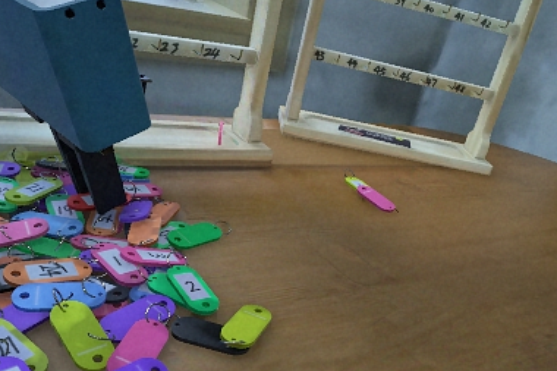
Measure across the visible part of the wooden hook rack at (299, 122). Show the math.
Actual size ≈ 28.9 cm
Edges: (303, 26), (515, 68)
Size in pixels = √((515 - 303)² + (68 - 26)²) = 216 px
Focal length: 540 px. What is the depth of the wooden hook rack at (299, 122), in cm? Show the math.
Depth = focal length × actual size / size in pixels = 540 × 28.9 / 216 = 72.2 cm
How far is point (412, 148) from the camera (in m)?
0.74
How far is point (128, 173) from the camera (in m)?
0.49
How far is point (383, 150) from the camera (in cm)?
72.5
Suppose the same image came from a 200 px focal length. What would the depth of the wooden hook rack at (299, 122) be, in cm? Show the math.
Depth = focal length × actual size / size in pixels = 200 × 28.9 / 216 = 26.8 cm
